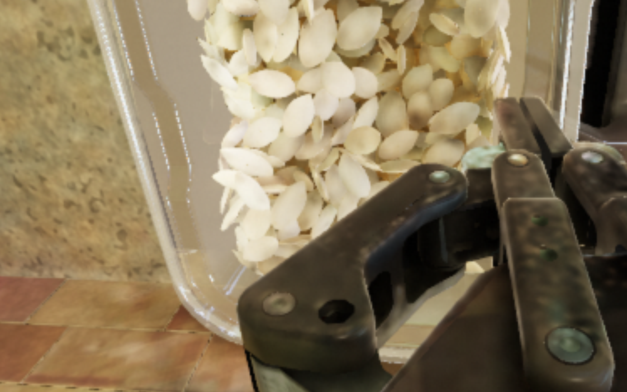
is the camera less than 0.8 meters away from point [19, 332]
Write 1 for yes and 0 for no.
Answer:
1
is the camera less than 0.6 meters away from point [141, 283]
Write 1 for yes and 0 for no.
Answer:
1
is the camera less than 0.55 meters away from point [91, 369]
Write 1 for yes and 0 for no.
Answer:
1
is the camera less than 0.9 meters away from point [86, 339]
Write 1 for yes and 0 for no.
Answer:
1
